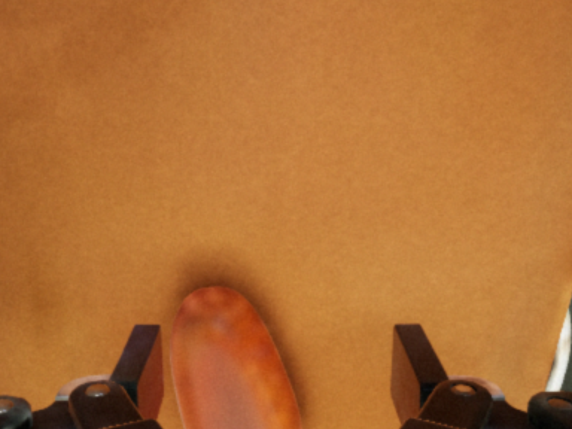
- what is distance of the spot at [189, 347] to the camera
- 10.5 in
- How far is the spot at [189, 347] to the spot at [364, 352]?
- 2.7 in
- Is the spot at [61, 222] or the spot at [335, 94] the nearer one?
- the spot at [335, 94]
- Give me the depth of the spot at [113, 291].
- 11.4 in
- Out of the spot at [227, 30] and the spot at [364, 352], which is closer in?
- the spot at [227, 30]
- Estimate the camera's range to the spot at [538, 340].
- 10.5 in
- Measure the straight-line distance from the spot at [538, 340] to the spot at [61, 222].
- 7.3 in
